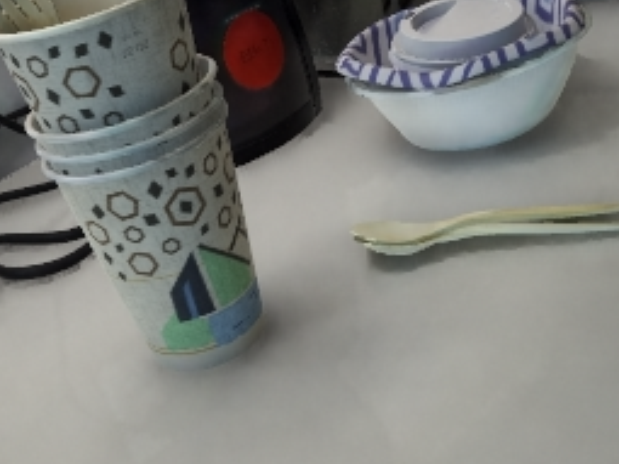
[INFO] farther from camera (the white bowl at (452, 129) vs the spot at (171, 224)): the white bowl at (452, 129)
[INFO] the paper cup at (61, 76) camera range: 16.3 inches
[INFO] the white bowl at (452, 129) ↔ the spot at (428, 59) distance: 1.7 inches
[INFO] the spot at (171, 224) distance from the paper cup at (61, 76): 3.1 inches
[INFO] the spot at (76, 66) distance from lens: 16.2 inches
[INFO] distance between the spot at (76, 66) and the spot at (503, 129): 11.4 inches
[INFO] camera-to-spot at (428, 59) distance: 24.2 inches
